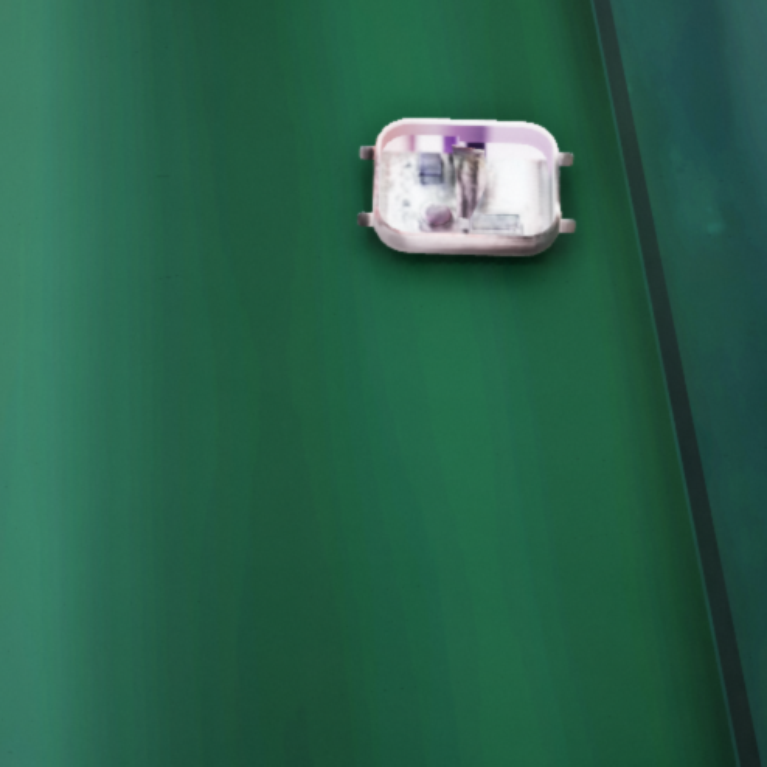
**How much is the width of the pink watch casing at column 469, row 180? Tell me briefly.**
Something like 4.6 centimetres.

